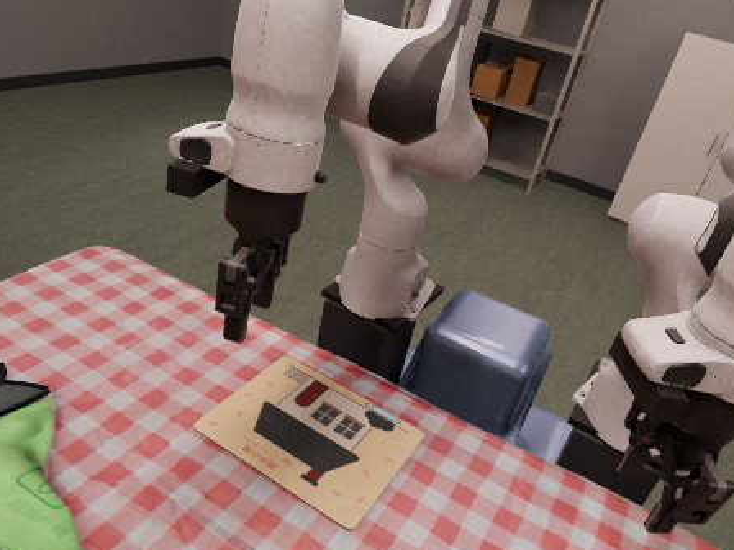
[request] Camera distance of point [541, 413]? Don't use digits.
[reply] one thousand four hundred sixty-nine millimetres
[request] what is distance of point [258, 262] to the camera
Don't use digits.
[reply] five hundred fifty-four millimetres
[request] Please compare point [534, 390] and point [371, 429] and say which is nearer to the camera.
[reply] point [371, 429]
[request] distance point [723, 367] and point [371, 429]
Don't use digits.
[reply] four hundred ninety-nine millimetres
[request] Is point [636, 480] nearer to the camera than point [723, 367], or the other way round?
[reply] point [723, 367]
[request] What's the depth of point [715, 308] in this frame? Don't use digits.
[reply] four hundred fifty-two millimetres
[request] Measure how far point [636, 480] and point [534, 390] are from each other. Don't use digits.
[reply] two hundred fifty millimetres
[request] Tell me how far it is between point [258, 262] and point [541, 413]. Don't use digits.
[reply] one thousand one hundred thirty-four millimetres
